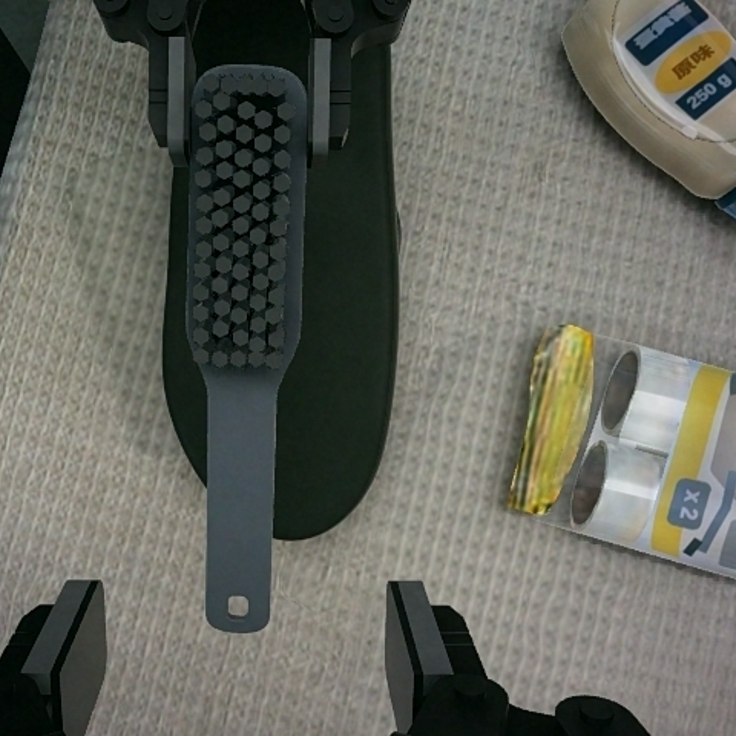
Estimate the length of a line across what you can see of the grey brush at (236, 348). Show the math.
Actual size ~ 3.6 cm
Edge pixels: (190, 347), (295, 350)
Size in the image = sqrt((295 - 190)**2 + (350 - 347)**2) = 105 px
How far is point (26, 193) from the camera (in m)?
0.502
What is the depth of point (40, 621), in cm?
18.2
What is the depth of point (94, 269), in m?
0.497
